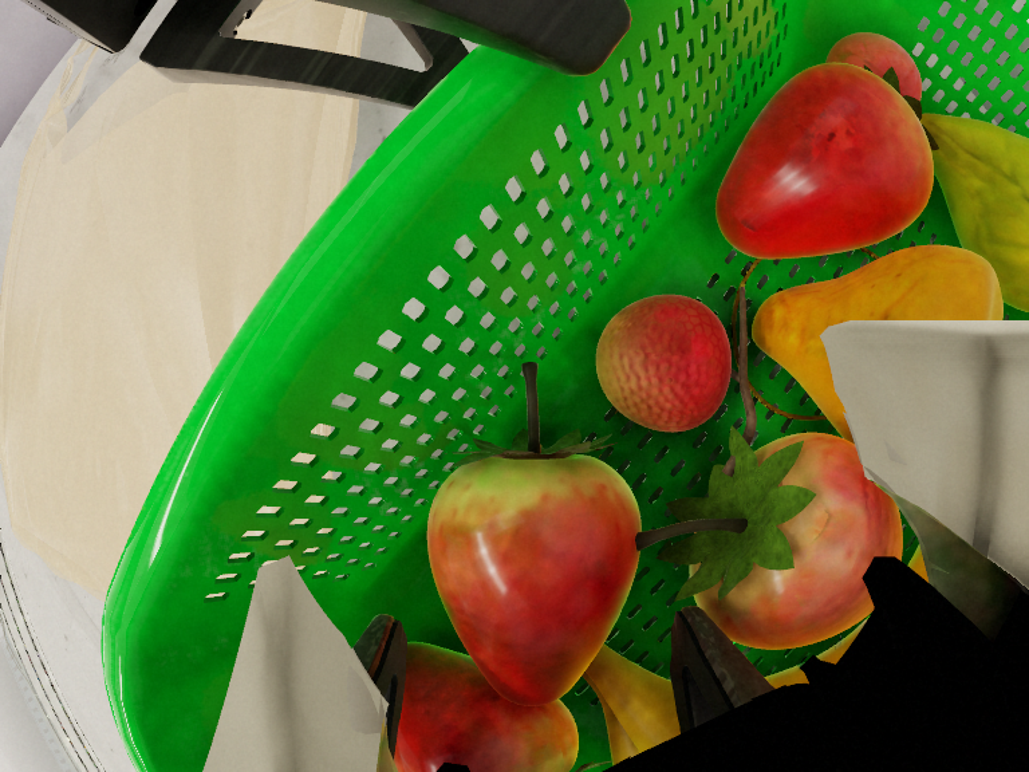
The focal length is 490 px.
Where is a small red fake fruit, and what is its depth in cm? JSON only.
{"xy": [651, 370], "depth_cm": 11.9}
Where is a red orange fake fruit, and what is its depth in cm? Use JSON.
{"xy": [512, 546], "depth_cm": 9.6}
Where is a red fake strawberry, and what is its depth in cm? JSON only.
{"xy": [828, 190], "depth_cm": 10.9}
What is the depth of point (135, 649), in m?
0.074
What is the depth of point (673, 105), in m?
0.106
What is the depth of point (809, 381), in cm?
12.1
